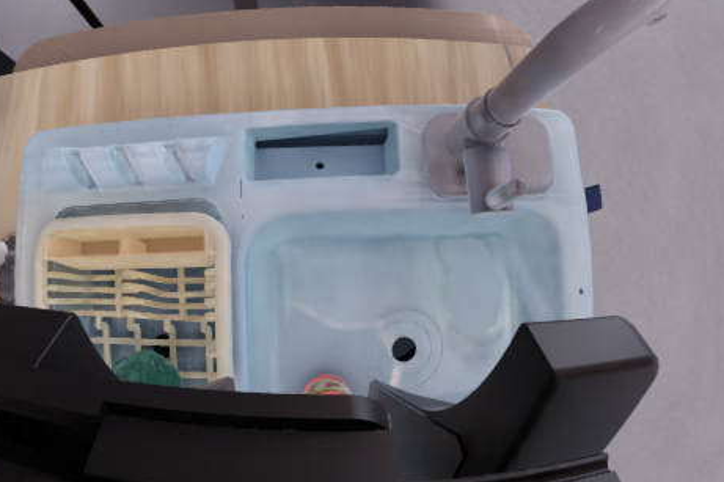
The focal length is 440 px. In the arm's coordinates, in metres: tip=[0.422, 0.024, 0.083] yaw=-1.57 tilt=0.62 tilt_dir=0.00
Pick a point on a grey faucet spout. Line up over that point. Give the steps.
Grey faucet spout: pixel (625, 8)
Going straight down, the gripper lands at: (303, 335)
Offset right in the picture: about 0.107 m
Offset up in the picture: about 0.130 m
Picture right, in the arm's axes = (cos(yaw), sin(yaw)) = (cos(-1.57), sin(-1.57)) = (0.001, -1.000)
Picture up, in the arm's axes = (-sin(yaw), cos(yaw)) = (1.000, 0.001)
Move = offset right * picture right + offset up * picture up = 0.107 * (0.001, -1.000) + 0.130 * (1.000, 0.001) = (0.130, -0.107) m
Target = tip + move = (0.422, 0.024) + (0.130, -0.107) = (0.552, -0.083) m
Distance to move = sqrt(0.130^2 + (-0.107)^2) = 0.168 m
Lined up before moving (within 0.02 m)? 0.168 >= 0.02, so no
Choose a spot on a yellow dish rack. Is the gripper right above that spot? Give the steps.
Yellow dish rack: pixel (113, 250)
Going straight down, the gripper lands at: (303, 335)
Offset right in the picture: about -0.136 m
Offset up in the picture: about 0.055 m
Picture right, in the arm's axes = (cos(yaw), sin(yaw)) = (cos(-1.57), sin(-1.57)) = (0.001, -1.000)
Picture up, in the arm's axes = (-sin(yaw), cos(yaw)) = (1.000, 0.001)
Move = offset right * picture right + offset up * picture up = -0.136 * (0.001, -1.000) + 0.055 * (1.000, 0.001) = (0.055, 0.136) m
Target = tip + move = (0.422, 0.024) + (0.055, 0.136) = (0.477, 0.160) m
Distance to move = sqrt(0.055^2 + 0.136^2) = 0.147 m
Lined up (within 0.02 m)? 0.147 >= 0.02, so no
